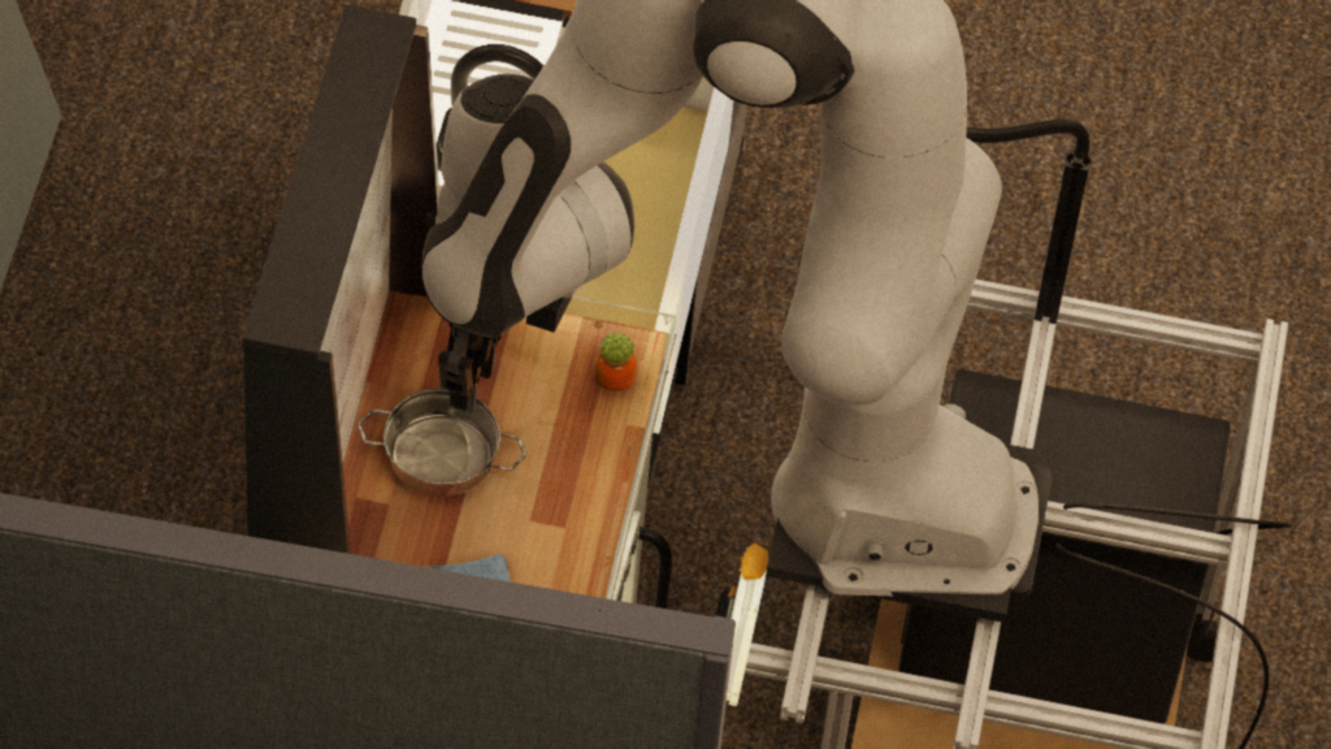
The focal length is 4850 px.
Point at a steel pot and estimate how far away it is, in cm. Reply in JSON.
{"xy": [463, 455], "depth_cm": 411.0}
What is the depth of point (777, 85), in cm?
351.0
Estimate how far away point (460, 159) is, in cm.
388.0
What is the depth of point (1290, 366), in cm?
487.3
